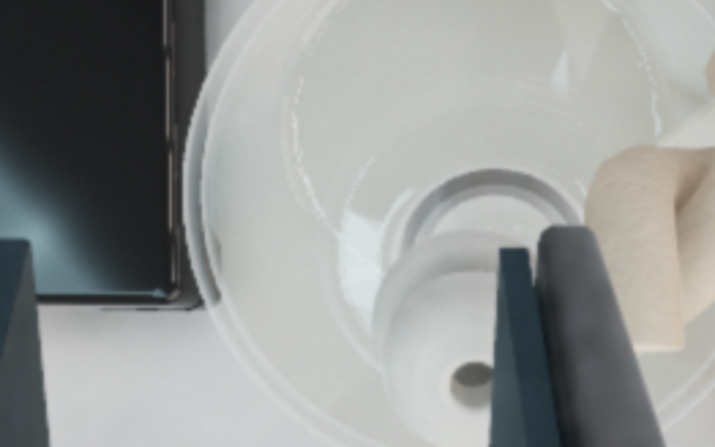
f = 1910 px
| the spot at pixel (x=195, y=396) distance from lens (inches) | 11.7 |
| the spot at pixel (x=713, y=437)–the spot at pixel (x=151, y=410) distance (inches) | 3.4 |
| measured depth of the spot at pixel (x=577, y=295) (inches) | 4.9 |
| straight-line distance the spot at pixel (x=623, y=200) to the spot at pixel (x=429, y=331) (inches) | 0.9 |
| depth at the spot at pixel (x=623, y=200) (inches) | 7.6 |
| the spot at pixel (x=151, y=410) depth (from camera) (inches) | 11.8 |
